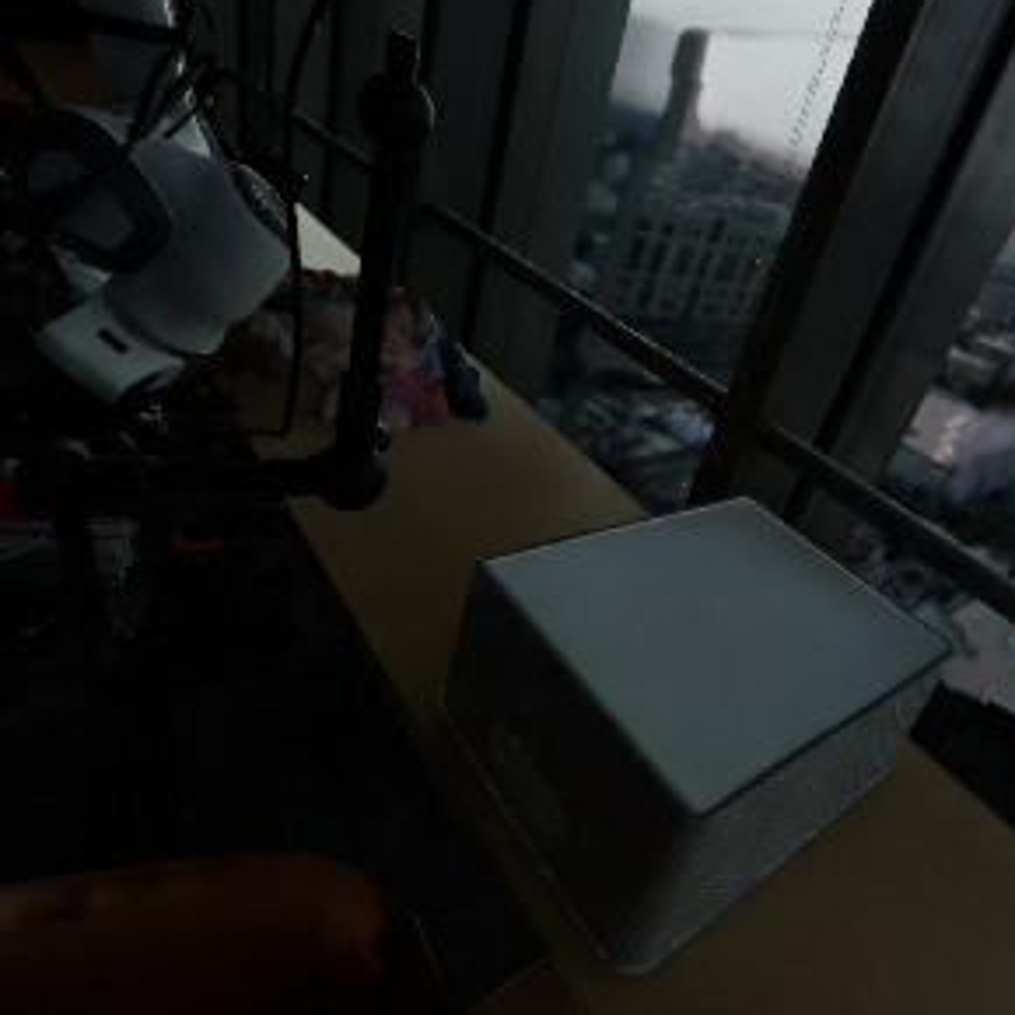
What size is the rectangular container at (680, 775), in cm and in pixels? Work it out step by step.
Actual size ≈ 38.9 cm
Edge pixels: (504, 813), (825, 552)
Size in pixels = √((825 - 504)² + (813 - 552)²) = 414 px
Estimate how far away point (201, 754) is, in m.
1.33
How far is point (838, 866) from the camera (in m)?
0.60
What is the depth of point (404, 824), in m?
1.31
